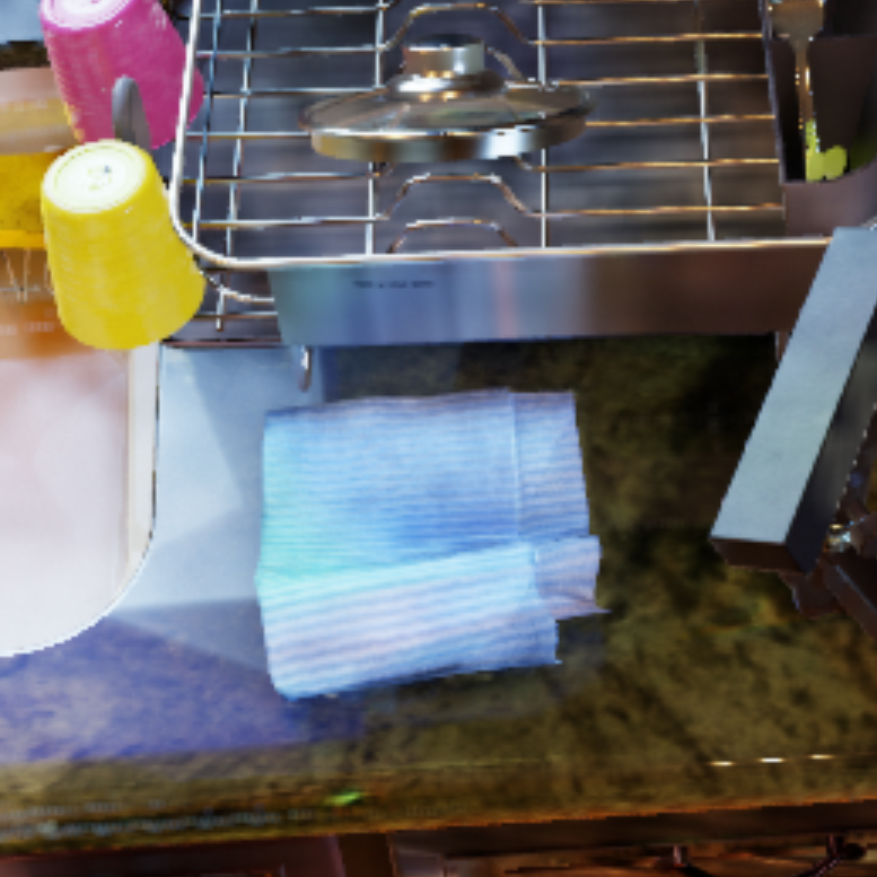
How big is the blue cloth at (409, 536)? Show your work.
Physical span ≈ 16.2 cm
Endpoints: (261, 557), (589, 511)
Span in the image = √((589 - 261)² + (557 - 511)²) = 331 px
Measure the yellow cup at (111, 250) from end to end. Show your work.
Physical span ≈ 10.5 cm
Endpoints: (71, 149), (150, 344)
Span in the image = √((150 - 71)² + (344 - 149)²) = 210 px
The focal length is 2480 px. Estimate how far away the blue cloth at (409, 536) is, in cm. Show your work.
Depth = focal length × physical span / span in the image = 2480 × 16.2 / 331 = 121.4 cm
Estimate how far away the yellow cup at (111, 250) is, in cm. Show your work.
Depth = focal length × physical span / span in the image = 2480 × 10.5 / 210 = 124.0 cm
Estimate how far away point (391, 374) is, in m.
1.290
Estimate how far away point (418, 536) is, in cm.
121.4
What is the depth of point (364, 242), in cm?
133.5
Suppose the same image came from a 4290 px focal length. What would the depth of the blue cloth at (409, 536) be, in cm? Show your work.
Depth = focal length × physical span / span in the image = 4290 × 16.2 / 331 = 210.0 cm
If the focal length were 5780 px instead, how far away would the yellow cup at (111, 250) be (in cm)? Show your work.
Depth = focal length × physical span / span in the image = 5780 × 10.5 / 210 = 289.0 cm
